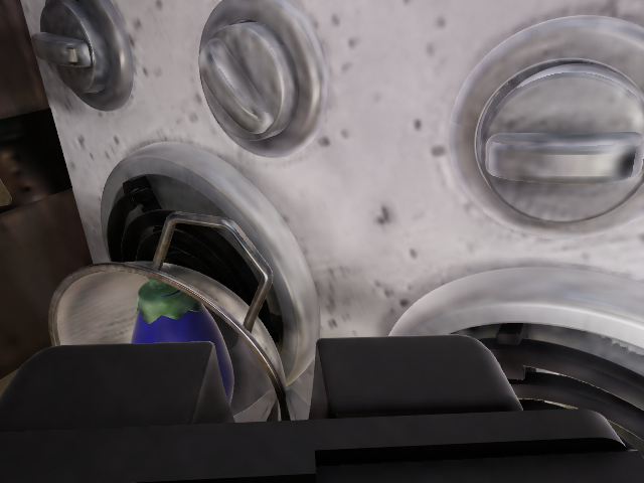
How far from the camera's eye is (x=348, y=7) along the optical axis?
12.7 centimetres

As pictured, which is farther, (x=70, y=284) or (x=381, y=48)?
(x=70, y=284)

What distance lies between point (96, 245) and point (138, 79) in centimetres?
12.7

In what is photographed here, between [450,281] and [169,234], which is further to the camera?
[450,281]

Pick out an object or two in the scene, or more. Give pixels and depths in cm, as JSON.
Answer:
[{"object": "stove knob", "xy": [74, 46], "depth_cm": 17.6}]

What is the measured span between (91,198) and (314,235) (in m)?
0.154

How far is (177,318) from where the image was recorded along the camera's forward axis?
147mm

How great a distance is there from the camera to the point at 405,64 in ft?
0.412

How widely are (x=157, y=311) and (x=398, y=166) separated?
0.300 feet

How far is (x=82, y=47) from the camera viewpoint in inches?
6.97

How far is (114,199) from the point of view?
217mm

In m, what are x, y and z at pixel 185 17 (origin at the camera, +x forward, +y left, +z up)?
(0.161, 0.049, 0.081)

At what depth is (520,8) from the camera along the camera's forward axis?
0.105 metres

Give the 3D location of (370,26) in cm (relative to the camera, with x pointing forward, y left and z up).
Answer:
(12.6, -1.4, 6.1)

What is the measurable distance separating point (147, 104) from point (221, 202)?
0.060 m

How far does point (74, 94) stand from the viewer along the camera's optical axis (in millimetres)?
218

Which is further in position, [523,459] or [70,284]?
[70,284]

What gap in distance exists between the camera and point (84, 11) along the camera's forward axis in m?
0.178
